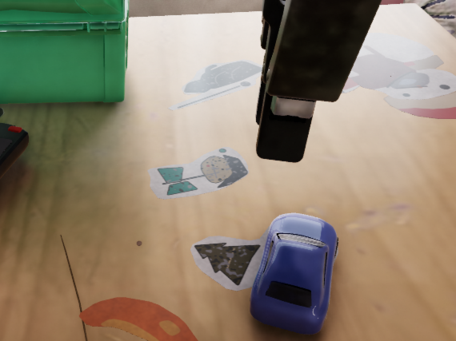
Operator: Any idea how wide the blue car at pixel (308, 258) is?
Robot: Probably around 1.2 in.
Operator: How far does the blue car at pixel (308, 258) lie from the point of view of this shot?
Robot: Roughly 9.9 in from the viewpoint.
